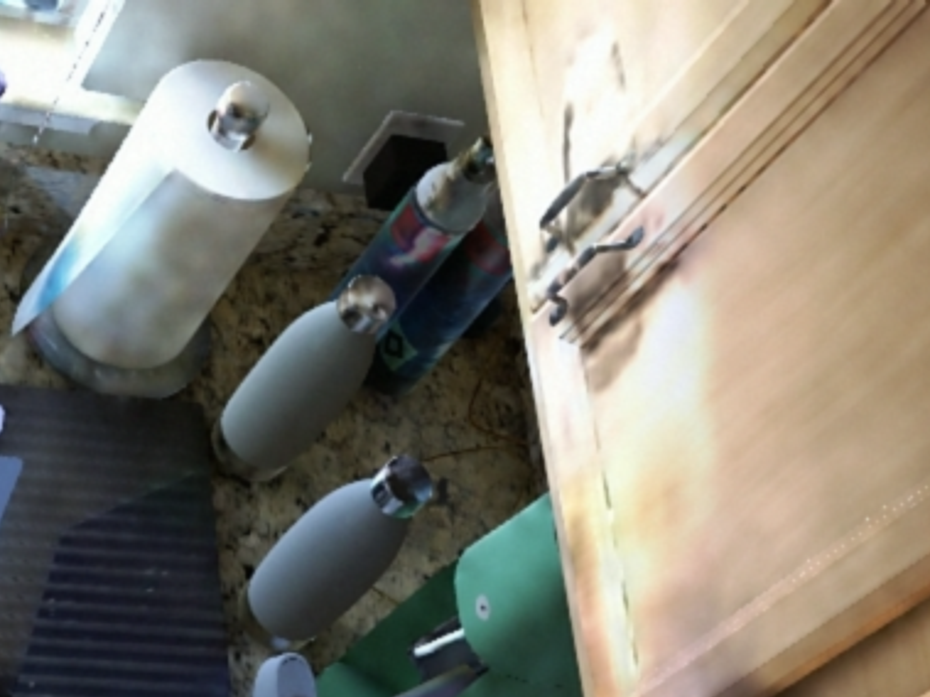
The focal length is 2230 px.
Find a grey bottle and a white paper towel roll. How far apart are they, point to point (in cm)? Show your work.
Grey bottle: at (322, 379), depth ≈ 188.2 cm
White paper towel roll: at (165, 258), depth ≈ 186.7 cm
Offset in the image plane ≈ 16.5 cm
Depth offset = 188.2 - 186.7 = 1.5 cm
Straight-line distance = √(offset in the image plane² + depth offset²) = √(16.5² + 1.5²) = 16.6 cm
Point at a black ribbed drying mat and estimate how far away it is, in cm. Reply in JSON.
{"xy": [94, 590], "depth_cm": 191.2}
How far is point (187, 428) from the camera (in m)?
2.02
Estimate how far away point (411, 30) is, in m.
1.88
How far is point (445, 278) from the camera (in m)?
1.99
